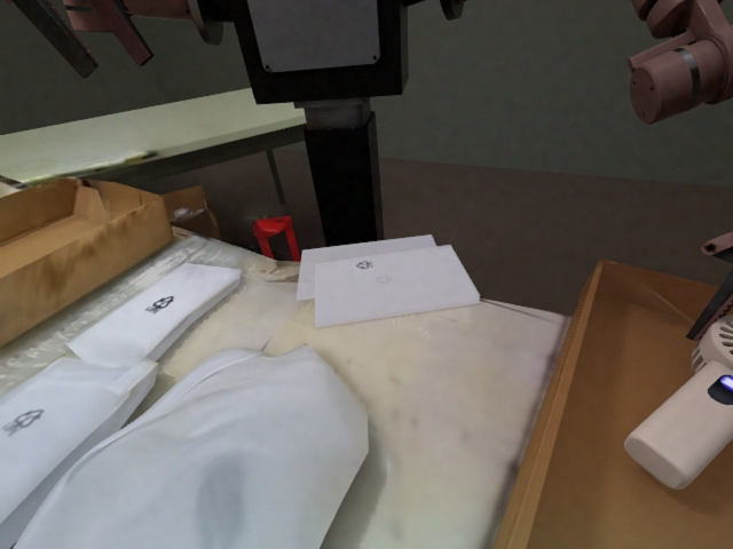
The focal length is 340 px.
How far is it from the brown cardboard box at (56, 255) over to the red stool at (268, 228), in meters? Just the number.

0.887

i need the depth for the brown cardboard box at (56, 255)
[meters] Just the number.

0.412

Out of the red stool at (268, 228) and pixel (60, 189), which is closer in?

pixel (60, 189)

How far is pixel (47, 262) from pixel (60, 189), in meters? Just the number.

0.327

